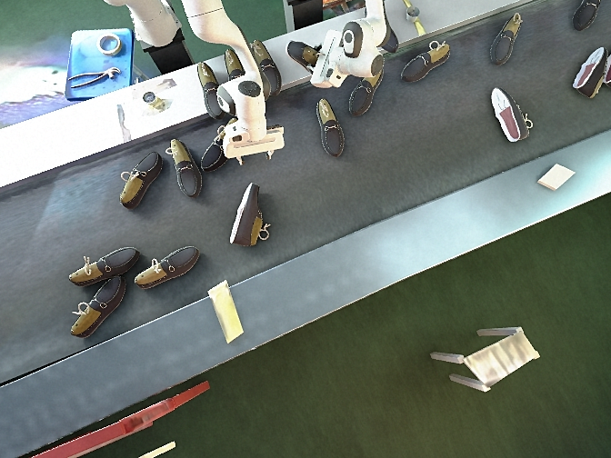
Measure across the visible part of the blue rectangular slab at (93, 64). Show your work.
Physical size ≈ 26.5 cm
Endpoints: (68, 64), (133, 64)
Size in the image = 133 - 68 = 65 px
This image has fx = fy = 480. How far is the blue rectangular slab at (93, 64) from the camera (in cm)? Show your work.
Distance = focal length · physical size / size in the image = 480 · 26.5 / 65 = 195.7 cm
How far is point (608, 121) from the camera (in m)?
1.96
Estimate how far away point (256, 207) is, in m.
1.75
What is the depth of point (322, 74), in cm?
164.6
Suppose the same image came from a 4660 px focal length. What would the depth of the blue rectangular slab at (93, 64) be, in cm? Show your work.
Distance = focal length · physical size / size in the image = 4660 · 26.5 / 65 = 1899.8 cm
